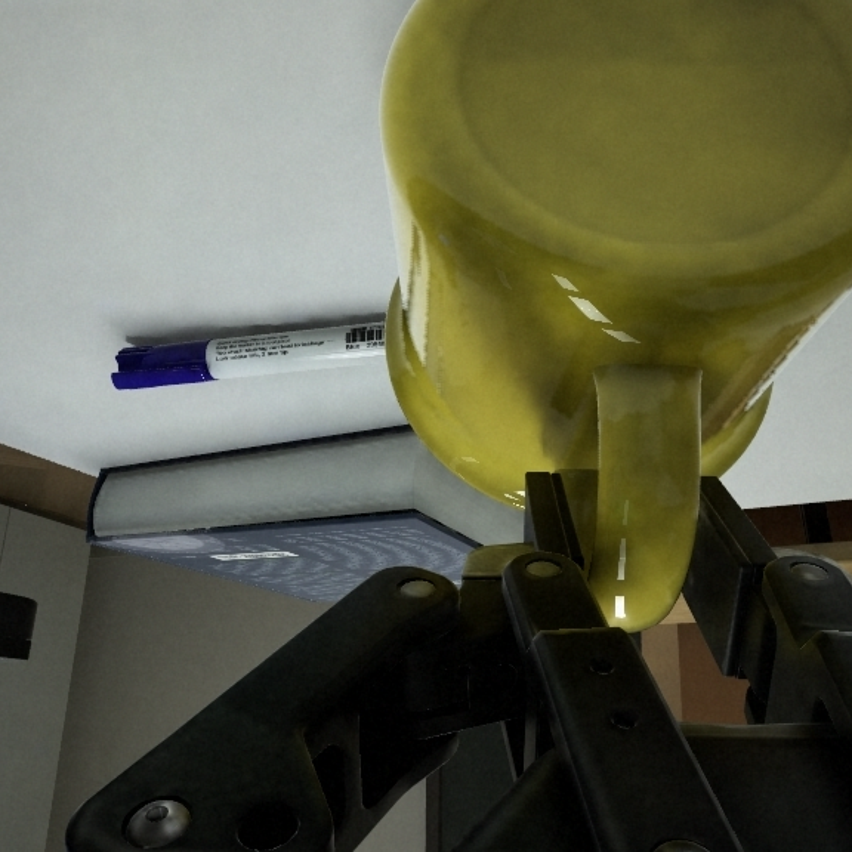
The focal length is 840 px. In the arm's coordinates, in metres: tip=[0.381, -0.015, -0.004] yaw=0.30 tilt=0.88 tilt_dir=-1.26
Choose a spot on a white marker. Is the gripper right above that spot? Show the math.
White marker: at (363, 336)
Going straight down, the gripper lands at: (613, 463)
Gap right in the image ≈ -0.066 m
Gap up in the image ≈ -0.106 m, after correcting for the viewing angle (in raw pixels, the point is above the landing spot)
Image right, in the arm's axes = (cos(yaw), sin(yaw)) = (cos(0.30), sin(0.30)) = (0.955, 0.296)
Image up, in the arm's axes = (-sin(yaw), cos(yaw)) = (-0.296, 0.955)
Move = gap right × image right + gap up × image up = -0.066 × (0.955, 0.296) + (-0.106) × (-0.296, 0.955) = (-0.032, -0.121) m
New position = tip + move = (0.381, -0.015) + (-0.032, -0.121) = (0.349, -0.136) m
Distance to move = √((-0.032)² + (-0.121)²) = 0.125 m
Lined up (within 0.02 m)? 0.125 ≥ 0.02, so no
